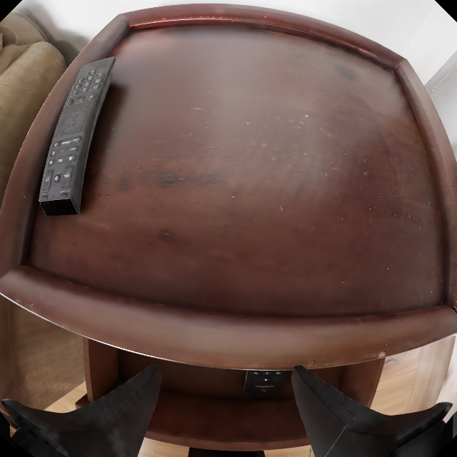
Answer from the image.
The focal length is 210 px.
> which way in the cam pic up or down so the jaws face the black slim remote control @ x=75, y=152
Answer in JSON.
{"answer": "up"}
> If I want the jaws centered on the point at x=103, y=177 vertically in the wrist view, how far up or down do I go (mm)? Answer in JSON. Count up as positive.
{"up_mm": 115}
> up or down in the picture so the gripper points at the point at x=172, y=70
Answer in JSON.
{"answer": "up"}
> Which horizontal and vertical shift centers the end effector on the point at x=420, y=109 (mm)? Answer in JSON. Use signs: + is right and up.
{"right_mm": 275, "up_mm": 239}
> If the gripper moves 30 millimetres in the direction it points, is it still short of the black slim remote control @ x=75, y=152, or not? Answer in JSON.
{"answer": true}
